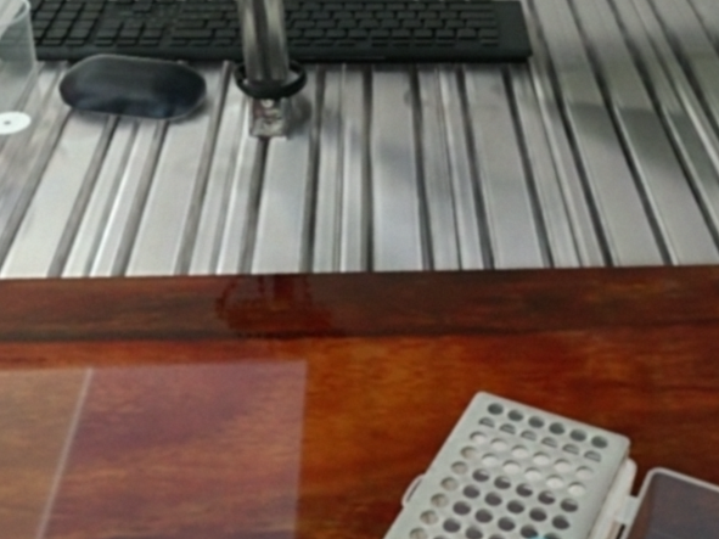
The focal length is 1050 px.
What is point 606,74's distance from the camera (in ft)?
2.975

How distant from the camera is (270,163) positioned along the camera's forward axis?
80.1 cm

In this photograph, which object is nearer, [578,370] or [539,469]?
[539,469]

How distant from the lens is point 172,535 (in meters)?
0.516

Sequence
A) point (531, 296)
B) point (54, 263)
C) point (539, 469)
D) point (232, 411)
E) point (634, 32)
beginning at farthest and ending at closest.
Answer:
point (634, 32), point (54, 263), point (531, 296), point (232, 411), point (539, 469)

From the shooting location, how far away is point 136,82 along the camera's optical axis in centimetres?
85.5

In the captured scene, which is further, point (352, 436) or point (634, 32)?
point (634, 32)

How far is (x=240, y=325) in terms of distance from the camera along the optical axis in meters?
0.646

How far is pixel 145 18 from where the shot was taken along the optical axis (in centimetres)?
97.6

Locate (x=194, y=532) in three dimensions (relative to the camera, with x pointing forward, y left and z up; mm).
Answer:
(517, 81, -129)

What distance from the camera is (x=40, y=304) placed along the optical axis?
67.0 centimetres

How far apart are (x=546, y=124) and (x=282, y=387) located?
1.172ft

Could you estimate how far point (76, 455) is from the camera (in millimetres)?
564

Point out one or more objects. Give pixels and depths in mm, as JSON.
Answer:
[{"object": "clear plastic cup", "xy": [10, 106], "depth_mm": 816}, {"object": "black keyboard", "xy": [468, 34], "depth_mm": 927}]

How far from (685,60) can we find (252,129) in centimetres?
39.5

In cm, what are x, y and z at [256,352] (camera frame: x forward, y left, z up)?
(62.5, 6.0, -4.9)

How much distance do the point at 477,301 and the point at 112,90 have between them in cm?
36.7

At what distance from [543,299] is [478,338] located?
5.7cm
